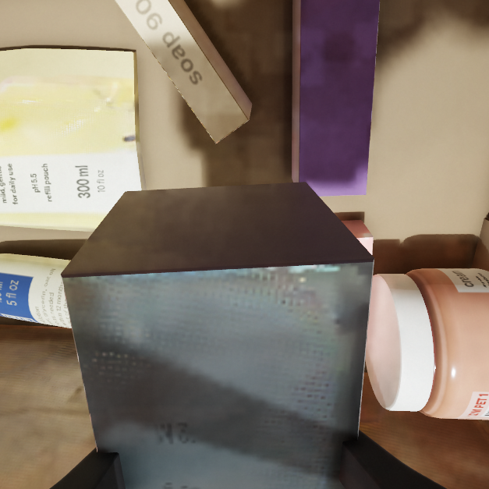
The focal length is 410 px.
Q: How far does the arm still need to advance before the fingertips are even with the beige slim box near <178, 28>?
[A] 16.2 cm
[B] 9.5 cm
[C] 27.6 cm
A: B
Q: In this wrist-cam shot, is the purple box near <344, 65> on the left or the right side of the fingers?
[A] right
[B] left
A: A
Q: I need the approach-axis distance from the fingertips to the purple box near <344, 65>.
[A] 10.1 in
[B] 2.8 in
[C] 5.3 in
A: C
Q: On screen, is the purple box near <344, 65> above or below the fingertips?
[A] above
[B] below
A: A
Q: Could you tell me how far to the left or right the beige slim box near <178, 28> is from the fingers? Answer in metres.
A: 0.018 m to the left
